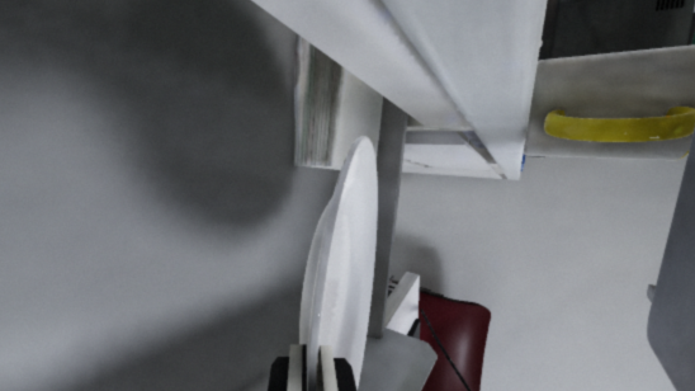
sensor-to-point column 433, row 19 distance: 107 millimetres.
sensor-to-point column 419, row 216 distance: 1697 millimetres.
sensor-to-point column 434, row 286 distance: 1668 millimetres.
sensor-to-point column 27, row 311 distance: 137 millimetres.
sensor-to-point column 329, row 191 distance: 405 millimetres.
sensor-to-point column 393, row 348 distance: 420 millimetres.
